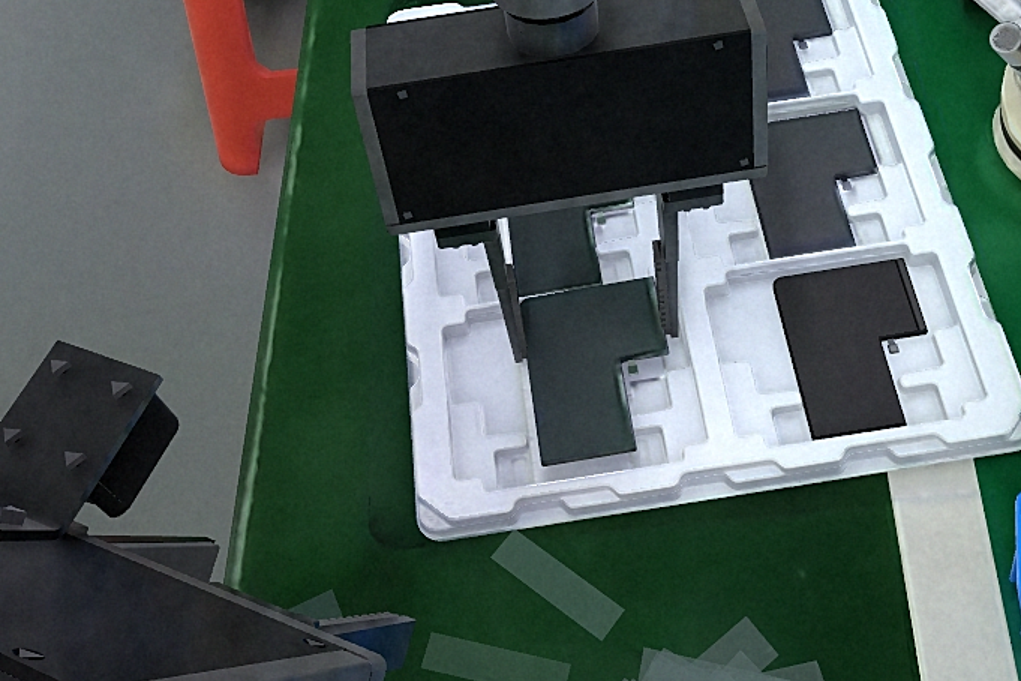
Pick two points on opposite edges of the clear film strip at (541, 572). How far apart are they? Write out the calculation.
True size ≈ 6.1 cm
Edges: (503, 543), (612, 625)
Apparent size = √((612 − 503)² + (625 − 543)²) = 136 px
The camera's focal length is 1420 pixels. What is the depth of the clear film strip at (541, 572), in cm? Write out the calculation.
Depth = focal length × true size / apparent size = 1420 × 6.1 / 136 = 63.7 cm
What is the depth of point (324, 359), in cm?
70.3
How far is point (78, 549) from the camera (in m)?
0.264
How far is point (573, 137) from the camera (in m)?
0.566
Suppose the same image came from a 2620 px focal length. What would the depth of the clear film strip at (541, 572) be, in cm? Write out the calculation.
Depth = focal length × true size / apparent size = 2620 × 6.1 / 136 = 117.5 cm
